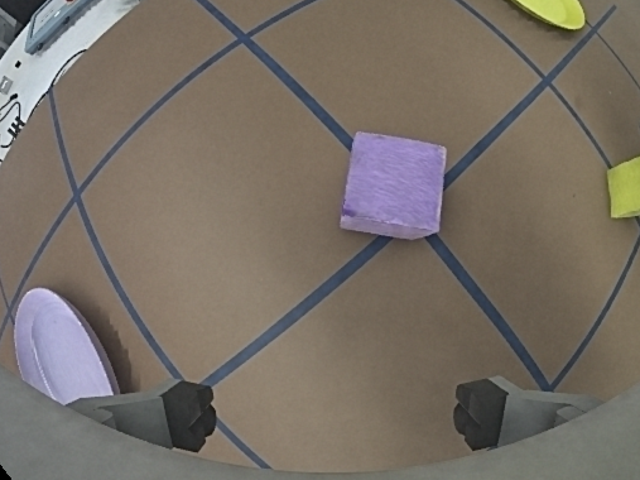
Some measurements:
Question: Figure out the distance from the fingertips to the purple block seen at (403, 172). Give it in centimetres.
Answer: 14 centimetres

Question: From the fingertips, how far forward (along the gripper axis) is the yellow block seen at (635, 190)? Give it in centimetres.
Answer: 10 centimetres

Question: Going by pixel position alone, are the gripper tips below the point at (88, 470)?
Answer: No

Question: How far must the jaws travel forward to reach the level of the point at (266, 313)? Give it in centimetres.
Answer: 14 centimetres

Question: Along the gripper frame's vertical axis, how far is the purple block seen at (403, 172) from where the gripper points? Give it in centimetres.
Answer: Up by 10 centimetres

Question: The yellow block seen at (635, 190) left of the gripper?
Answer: No

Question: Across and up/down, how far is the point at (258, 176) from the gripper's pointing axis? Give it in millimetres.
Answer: Left by 65 millimetres / up by 117 millimetres

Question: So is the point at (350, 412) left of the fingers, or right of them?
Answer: Right

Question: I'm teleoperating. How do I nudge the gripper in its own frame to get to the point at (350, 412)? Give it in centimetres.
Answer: Right by 1 centimetre / down by 8 centimetres / forward by 14 centimetres

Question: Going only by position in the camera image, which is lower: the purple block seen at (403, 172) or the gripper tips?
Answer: The gripper tips

